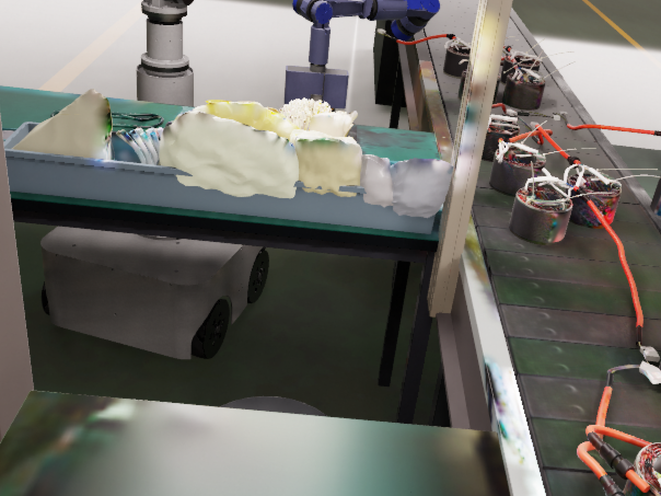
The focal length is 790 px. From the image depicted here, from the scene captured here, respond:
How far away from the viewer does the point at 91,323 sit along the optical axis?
240.8cm

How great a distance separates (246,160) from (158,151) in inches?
8.22

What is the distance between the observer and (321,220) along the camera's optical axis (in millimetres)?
1577

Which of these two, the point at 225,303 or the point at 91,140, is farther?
the point at 225,303

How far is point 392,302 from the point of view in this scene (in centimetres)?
226.9

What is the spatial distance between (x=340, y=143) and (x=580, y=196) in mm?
510

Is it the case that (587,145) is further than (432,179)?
Yes

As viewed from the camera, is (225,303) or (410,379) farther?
(225,303)

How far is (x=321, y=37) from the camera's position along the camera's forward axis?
1842mm

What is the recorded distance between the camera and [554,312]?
137.1 centimetres

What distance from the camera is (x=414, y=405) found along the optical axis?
179.8cm

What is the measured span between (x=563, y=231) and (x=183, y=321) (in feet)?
3.848

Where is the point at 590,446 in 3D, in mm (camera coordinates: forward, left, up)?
(974, -328, -250)

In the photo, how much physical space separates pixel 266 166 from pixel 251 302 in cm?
127.1

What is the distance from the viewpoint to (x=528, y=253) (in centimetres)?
155.8

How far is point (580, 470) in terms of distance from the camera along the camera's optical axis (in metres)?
1.031

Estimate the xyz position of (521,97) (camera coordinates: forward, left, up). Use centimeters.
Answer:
(234.3, -57.0, 44.7)

